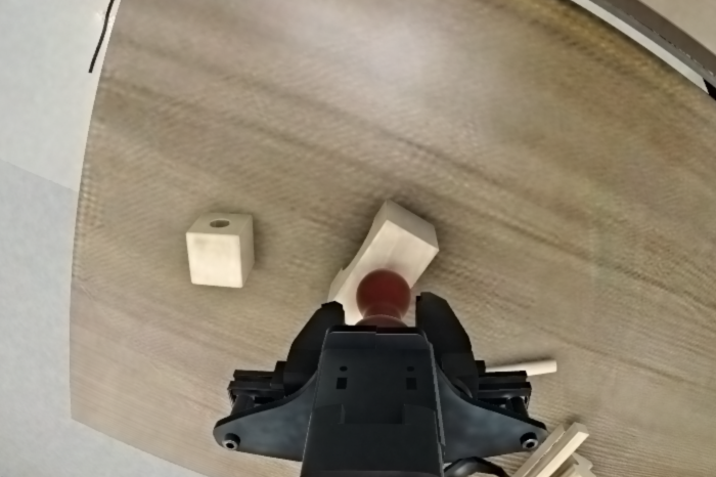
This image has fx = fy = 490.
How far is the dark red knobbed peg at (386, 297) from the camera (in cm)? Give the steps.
Physical span ≈ 2.4 cm
Edge pixels: (356, 296), (411, 298)
Apparent span = sqrt((411 - 356)^2 + (298 - 296)^2) = 55 px
Distance = focal length * physical span / apparent span = 490 * 2.4 / 55 = 21.4 cm
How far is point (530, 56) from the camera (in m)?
0.218
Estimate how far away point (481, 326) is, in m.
0.284
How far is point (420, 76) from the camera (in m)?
0.224
